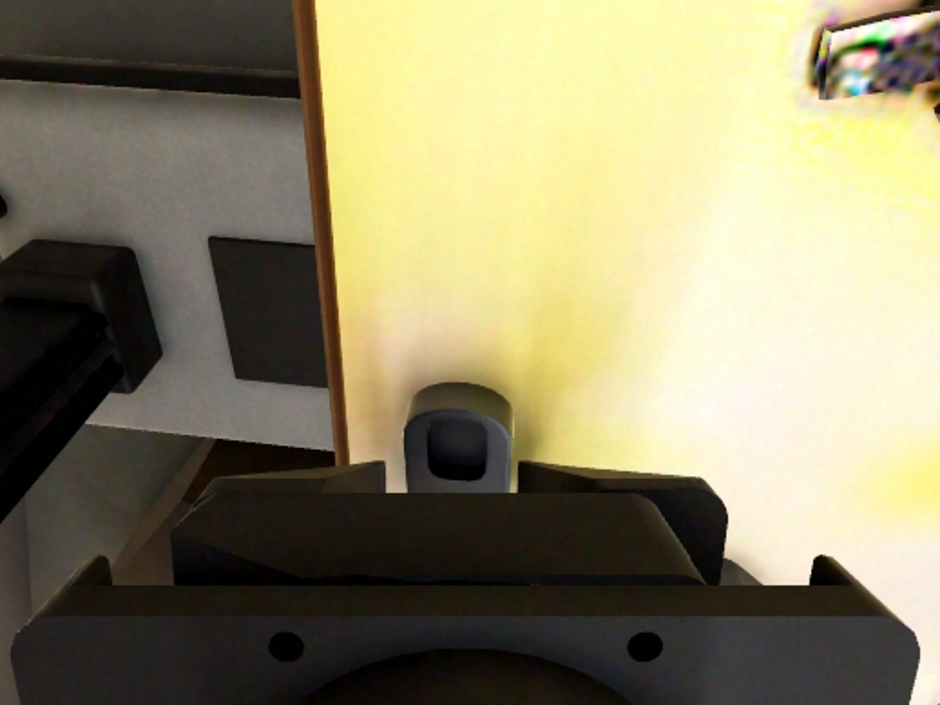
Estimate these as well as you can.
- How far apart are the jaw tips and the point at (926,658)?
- roughly 6.5 inches
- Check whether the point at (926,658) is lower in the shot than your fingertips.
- yes
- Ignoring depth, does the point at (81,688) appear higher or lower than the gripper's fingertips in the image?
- lower
